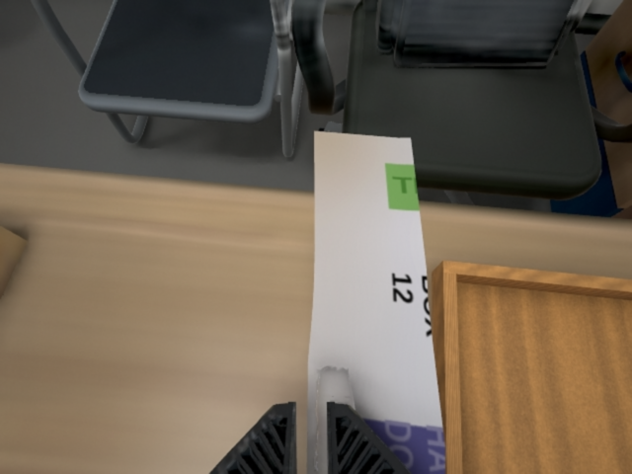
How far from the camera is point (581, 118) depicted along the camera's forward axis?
0.74 m

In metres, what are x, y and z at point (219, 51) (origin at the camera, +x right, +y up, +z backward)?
(-0.218, 0.419, -0.894)

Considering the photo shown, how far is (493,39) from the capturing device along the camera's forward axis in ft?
2.38

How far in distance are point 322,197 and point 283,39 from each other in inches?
29.20

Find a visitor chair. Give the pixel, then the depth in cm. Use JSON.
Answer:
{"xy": [171, 68], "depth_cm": 87.4}

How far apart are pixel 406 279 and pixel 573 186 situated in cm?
71.9

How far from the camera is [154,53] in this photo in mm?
889

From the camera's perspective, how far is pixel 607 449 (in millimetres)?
224

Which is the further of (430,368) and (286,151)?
(286,151)

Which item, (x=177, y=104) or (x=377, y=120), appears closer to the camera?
(x=377, y=120)

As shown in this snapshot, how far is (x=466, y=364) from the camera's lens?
0.789ft

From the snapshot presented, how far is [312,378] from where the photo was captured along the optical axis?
4.28 inches

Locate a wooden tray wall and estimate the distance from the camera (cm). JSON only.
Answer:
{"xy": [484, 274], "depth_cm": 24.5}

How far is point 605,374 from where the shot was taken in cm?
23.9

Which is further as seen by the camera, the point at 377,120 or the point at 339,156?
the point at 377,120

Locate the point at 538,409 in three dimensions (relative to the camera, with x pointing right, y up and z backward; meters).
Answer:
(0.130, -0.101, -0.232)

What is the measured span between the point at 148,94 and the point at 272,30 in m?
0.32

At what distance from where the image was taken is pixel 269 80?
86.9cm

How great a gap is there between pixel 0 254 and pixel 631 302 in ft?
1.34
